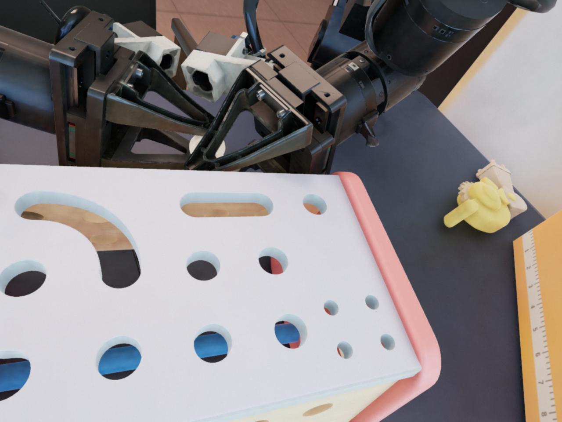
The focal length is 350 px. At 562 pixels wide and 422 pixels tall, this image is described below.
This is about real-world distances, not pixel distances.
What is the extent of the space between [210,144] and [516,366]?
0.394 metres

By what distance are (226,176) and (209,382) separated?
0.355ft

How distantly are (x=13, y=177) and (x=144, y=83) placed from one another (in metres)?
0.118

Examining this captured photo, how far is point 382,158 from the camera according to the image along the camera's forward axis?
52.3 centimetres

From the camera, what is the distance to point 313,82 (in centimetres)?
21.4

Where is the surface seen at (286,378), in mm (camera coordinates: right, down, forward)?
(2, 68, 142)

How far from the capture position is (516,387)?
35.6cm

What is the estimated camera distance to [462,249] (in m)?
0.455

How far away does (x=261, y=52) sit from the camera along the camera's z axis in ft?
0.962

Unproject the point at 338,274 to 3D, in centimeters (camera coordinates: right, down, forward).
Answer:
(3.0, 3.3, 18.1)

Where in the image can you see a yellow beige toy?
[485, 199]

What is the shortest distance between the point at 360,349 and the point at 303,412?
4.4 cm

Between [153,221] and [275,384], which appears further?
[153,221]

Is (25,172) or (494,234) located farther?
(494,234)

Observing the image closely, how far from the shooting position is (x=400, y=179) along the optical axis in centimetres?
50.6

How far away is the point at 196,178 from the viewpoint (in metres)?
0.191

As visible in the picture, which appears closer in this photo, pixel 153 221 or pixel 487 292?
pixel 153 221

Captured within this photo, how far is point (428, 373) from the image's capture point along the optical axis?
0.164 metres
